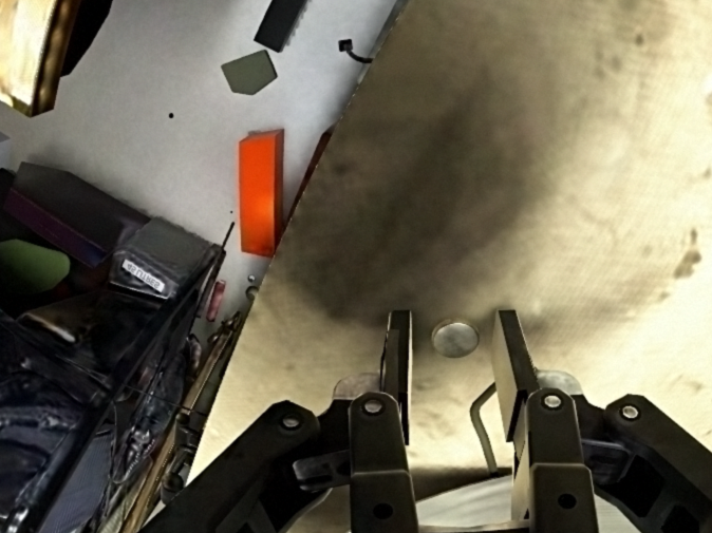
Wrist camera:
Now find how far the grey disc seen at column 453, row 331 is from the dark bag seen at column 11, row 449. Measure in inches. Format: JSON
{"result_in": 30.8}

Now find how far the spot at column 165, row 50 is from the orange case seen at column 267, row 173. Measure in inches. Format: JSON
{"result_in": 17.2}

Now find how far the spot at column 583, row 168 is from the spot at column 486, row 240. Measure in inches. Format: JSON
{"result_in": 1.4}

Now find how far the spot at column 456, row 419 is from the spot at column 101, row 13. Measure in inches. Format: JSON
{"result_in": 16.3}

Now find how far the spot at column 561, row 121 is from the spot at column 267, row 344. Measure in inches. Format: JSON
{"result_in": 4.7}

Give me the depth of the grey disc seen at column 453, row 331. Measure in inches. Format: JSON
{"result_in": 5.3}

